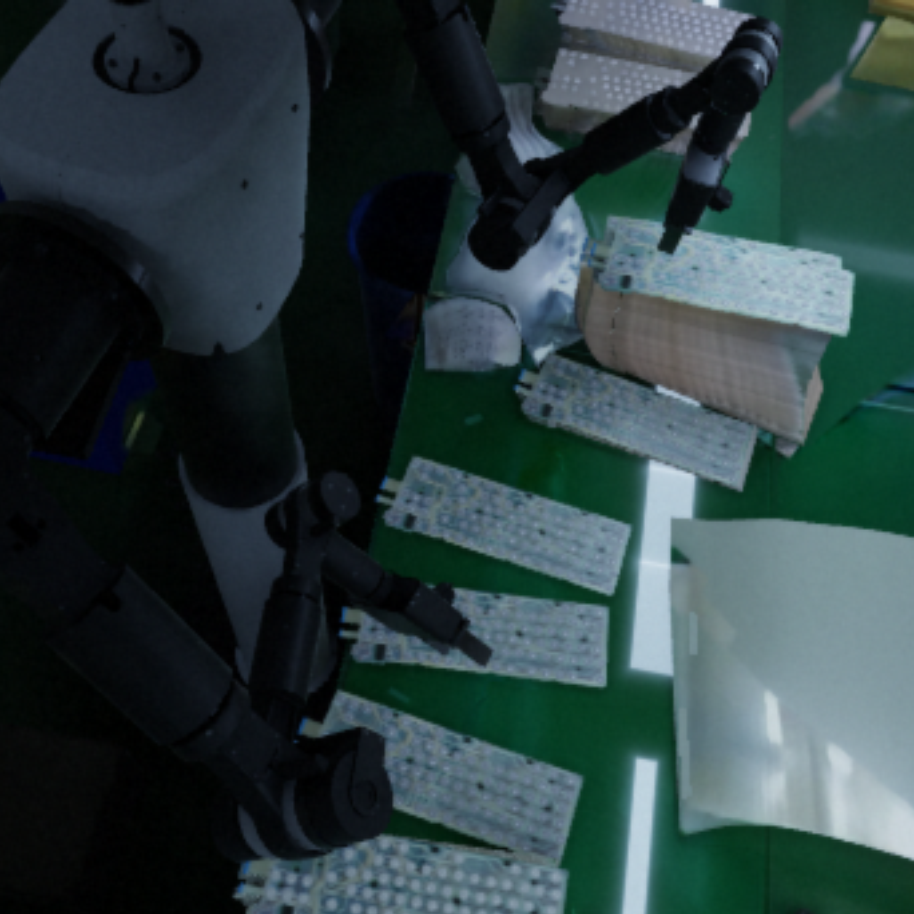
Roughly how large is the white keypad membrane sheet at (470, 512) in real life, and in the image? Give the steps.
Actual size: about 37.4 cm
Opposite edges: (382, 484), (622, 560)
Apparent size = sqrt((622 - 382)^2 + (560 - 484)^2) = 252 px
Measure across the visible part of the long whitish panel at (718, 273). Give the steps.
Actual size: about 37.6 cm
Opposite edges: (590, 249), (852, 300)
Apparent size = sqrt((852 - 590)^2 + (300 - 249)^2) = 267 px
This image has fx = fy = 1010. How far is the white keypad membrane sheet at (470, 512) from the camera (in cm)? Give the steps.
Depth = focal length * actual size / apparent size = 1010 * 37.4 / 252 = 149.9 cm
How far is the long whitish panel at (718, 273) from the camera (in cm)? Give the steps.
Depth = focal length * actual size / apparent size = 1010 * 37.6 / 267 = 142.2 cm
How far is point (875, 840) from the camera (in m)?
1.251
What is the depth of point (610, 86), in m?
1.774
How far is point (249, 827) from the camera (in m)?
0.862
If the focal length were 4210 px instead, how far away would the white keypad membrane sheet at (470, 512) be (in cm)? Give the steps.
Depth = focal length * actual size / apparent size = 4210 * 37.4 / 252 = 624.8 cm
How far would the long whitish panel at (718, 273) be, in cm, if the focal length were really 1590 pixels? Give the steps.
Depth = focal length * actual size / apparent size = 1590 * 37.6 / 267 = 223.9 cm
